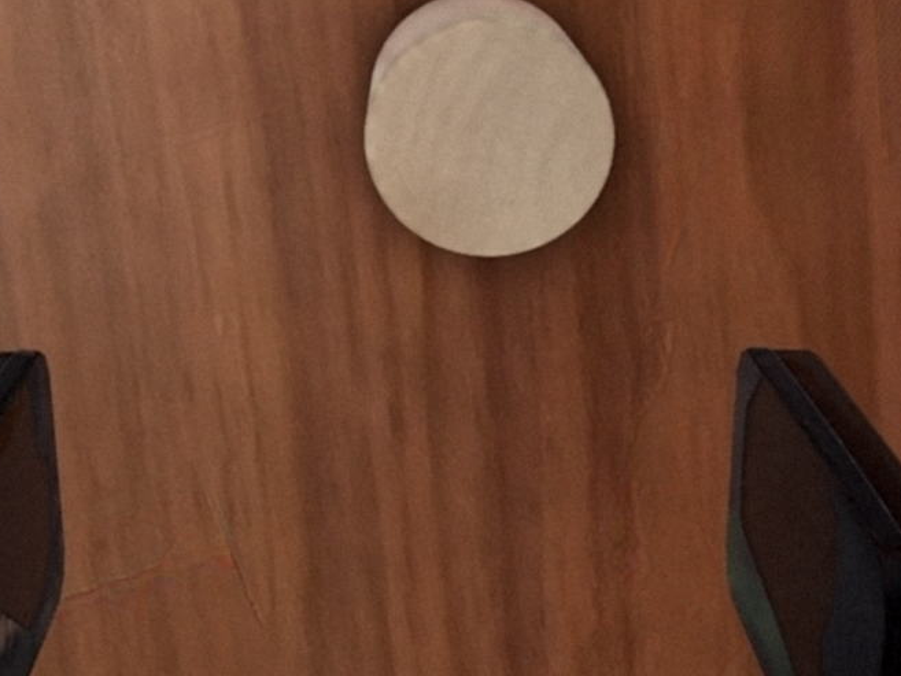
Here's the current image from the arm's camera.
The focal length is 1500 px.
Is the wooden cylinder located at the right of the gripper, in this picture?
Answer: Yes
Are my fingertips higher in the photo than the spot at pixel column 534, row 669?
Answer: Yes
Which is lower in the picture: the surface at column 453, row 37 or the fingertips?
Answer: The fingertips
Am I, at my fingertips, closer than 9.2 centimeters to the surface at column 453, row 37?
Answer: Yes
